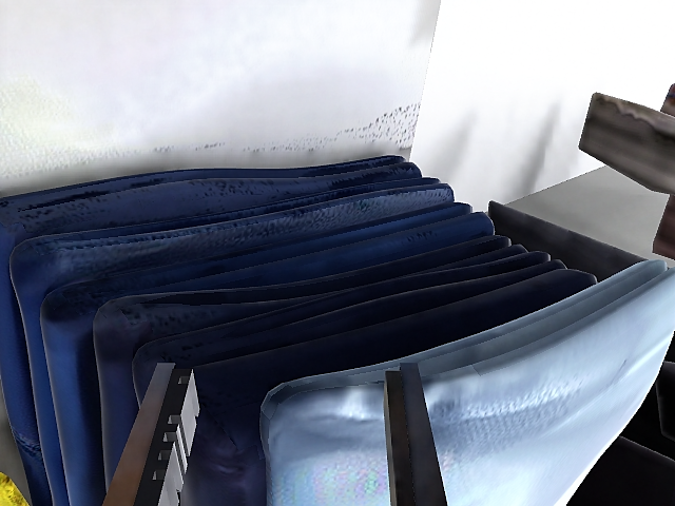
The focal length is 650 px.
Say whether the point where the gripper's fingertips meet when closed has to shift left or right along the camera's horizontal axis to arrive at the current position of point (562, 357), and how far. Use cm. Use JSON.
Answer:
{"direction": "right", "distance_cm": 8.5}

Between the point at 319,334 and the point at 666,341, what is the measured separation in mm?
157

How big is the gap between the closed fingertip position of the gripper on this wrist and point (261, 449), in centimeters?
6.3

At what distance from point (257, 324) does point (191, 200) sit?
8.2 centimetres

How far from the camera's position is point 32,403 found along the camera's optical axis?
0.299m

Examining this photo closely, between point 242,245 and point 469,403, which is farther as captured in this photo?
point 242,245

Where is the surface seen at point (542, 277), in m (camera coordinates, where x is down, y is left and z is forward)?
(0.012, -0.100, 0.320)

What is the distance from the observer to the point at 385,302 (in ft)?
0.858

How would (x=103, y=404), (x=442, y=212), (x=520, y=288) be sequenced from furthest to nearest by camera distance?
(x=442, y=212) > (x=520, y=288) > (x=103, y=404)

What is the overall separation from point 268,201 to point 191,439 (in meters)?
0.201

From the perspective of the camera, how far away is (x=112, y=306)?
0.738ft

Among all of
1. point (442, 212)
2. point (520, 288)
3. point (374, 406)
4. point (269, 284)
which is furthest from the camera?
point (442, 212)

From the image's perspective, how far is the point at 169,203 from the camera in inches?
11.19

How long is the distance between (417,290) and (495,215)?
178.1cm

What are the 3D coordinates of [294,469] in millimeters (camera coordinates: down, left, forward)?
(63, 13, 192)

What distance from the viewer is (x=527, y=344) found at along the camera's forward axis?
0.223 m

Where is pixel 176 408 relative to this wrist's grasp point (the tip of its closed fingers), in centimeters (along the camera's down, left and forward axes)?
(0.1, 2.0, -1.3)

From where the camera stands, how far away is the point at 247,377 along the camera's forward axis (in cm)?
20.7

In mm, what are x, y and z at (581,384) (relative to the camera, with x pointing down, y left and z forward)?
(47, -87, 234)

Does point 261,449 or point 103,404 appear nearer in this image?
point 261,449

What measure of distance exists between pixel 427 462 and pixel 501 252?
253 mm

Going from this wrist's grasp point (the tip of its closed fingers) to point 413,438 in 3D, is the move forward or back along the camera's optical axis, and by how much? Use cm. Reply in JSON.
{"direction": "back", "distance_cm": 1.8}

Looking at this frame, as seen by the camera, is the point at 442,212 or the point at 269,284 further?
the point at 442,212

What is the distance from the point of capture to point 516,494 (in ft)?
0.787

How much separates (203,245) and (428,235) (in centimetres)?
12.3

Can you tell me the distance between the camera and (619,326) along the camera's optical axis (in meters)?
0.241

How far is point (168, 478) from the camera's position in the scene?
0.113 m
